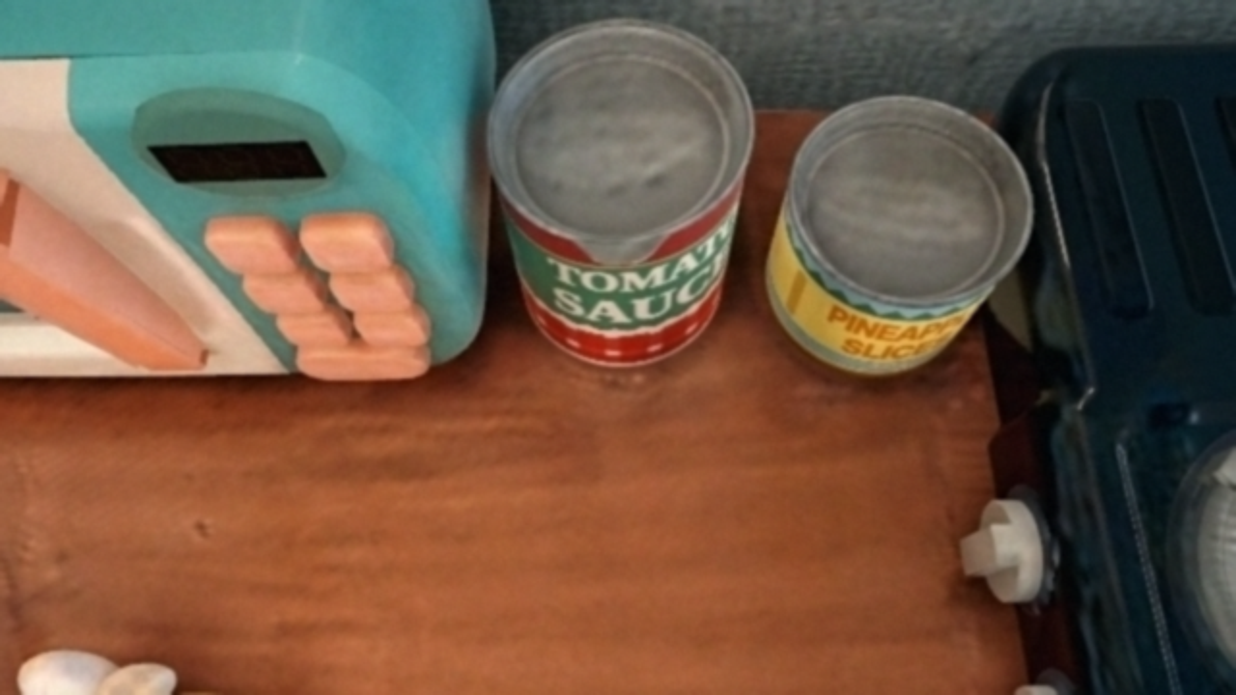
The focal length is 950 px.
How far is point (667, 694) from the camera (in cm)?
26.3
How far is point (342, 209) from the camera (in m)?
0.203
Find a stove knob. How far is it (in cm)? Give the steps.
Location: (1016, 531)
Edges: (1001, 500), (1001, 600)
Apparent size = 600 − 500 = 100 px
True size ≈ 2.7 cm
Depth = focal length × true size ÷ apparent size = 950 × 2.7 ÷ 100 = 25.6 cm
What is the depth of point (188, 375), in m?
0.301
